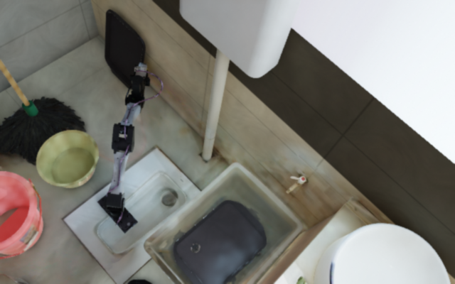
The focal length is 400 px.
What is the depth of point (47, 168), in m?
1.97
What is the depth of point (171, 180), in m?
2.09
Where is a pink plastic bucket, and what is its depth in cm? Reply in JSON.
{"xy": [15, 239], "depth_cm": 157.7}
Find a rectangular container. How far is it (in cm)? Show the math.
Position in the image: (226, 229)
Edges: (191, 200), (259, 276)
Apparent span = √((259 - 191)² + (276 - 200)²) = 102 px
True span ≈ 45.3 cm
Depth = focal length · true span / apparent span = 400 · 45.3 / 102 = 177.6 cm
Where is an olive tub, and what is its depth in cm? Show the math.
Position in the image: (76, 160)
Edges: (60, 186), (74, 129)
Apparent span = √((74 - 60)² + (186 - 129)²) = 59 px
True span ≈ 29.8 cm
Depth = focal length · true span / apparent span = 400 · 29.8 / 59 = 202.0 cm
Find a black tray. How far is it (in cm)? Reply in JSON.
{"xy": [118, 40], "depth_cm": 214.2}
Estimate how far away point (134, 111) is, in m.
1.89
